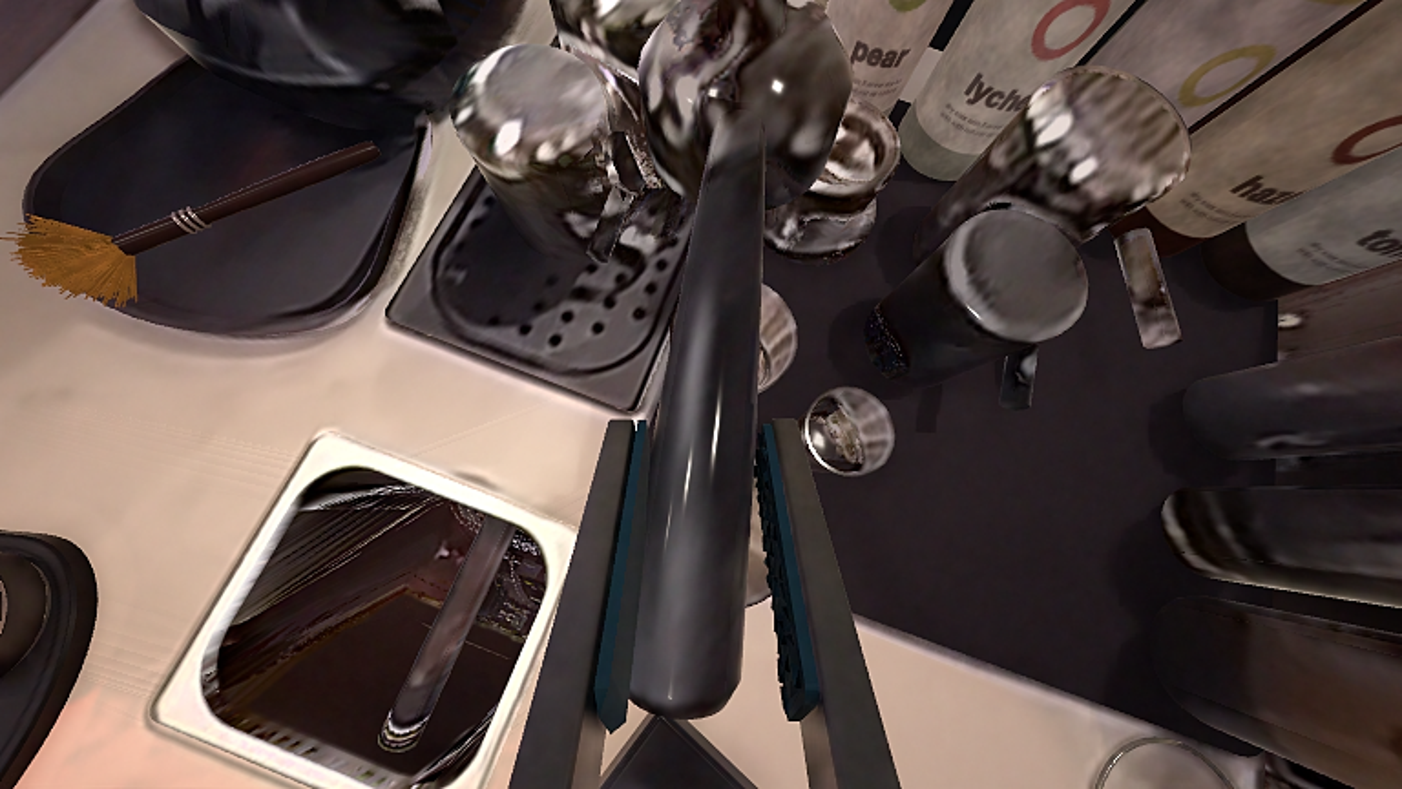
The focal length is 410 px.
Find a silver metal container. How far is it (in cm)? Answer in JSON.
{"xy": [541, 152], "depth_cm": 19.4}
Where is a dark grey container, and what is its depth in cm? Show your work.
Location: (942, 313)
Edge pixels: (914, 270), (1042, 342)
Apparent size = √((1042 − 914)² + (342 − 270)²) = 147 px
Physical size ≈ 6.8 cm
Depth = focal length × physical size / apparent size = 410 × 6.8 / 147 = 19.0 cm
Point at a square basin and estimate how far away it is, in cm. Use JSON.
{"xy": [353, 683], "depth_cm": 26.1}
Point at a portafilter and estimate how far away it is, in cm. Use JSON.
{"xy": [745, 106], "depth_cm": 11.7}
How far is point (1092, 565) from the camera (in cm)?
24.6
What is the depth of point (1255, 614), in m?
0.209
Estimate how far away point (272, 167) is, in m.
0.279
